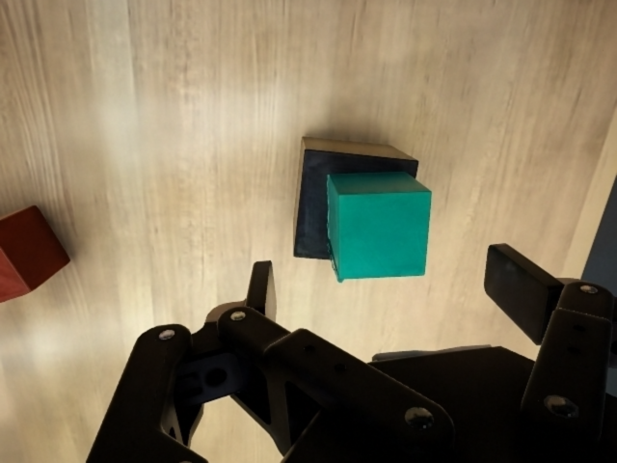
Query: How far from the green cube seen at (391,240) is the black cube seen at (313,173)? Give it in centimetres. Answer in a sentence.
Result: The distance separating the black cube seen at (313,173) and the green cube seen at (391,240) is roughly 6.2 centimeters.
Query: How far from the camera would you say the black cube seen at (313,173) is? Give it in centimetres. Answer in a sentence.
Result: As far as I can tell, the black cube seen at (313,173) is 22.1 centimeters from the camera.
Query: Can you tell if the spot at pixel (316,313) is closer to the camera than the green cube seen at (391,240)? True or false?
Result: false
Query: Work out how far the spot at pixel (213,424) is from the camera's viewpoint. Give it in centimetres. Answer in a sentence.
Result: The spot at pixel (213,424) appears at a camera distance of 36.9 centimeters.
